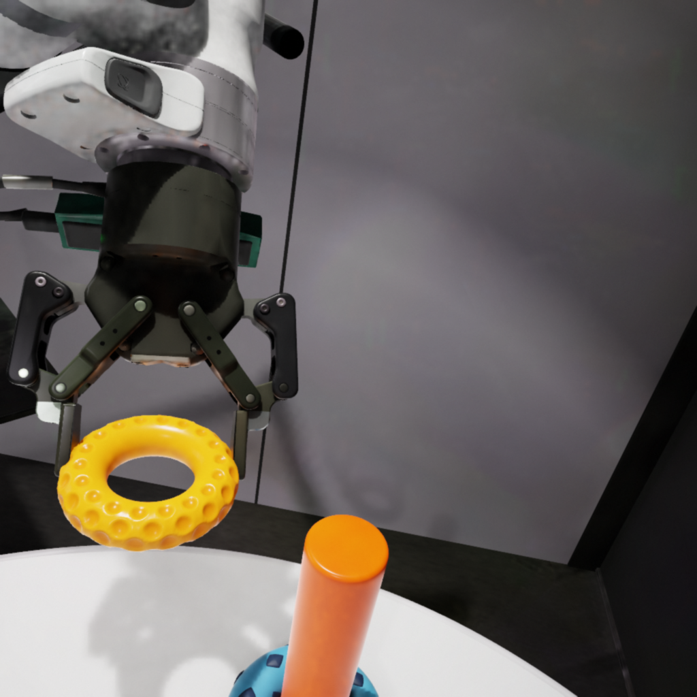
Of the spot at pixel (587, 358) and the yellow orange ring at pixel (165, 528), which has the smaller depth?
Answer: the yellow orange ring at pixel (165, 528)
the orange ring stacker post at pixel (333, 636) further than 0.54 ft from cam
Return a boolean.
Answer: true
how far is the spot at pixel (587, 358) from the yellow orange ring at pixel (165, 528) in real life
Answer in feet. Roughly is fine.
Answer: around 5 ft
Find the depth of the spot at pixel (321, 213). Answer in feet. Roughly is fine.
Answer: around 5 ft
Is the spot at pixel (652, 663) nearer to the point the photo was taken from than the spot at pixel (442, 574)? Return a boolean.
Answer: true
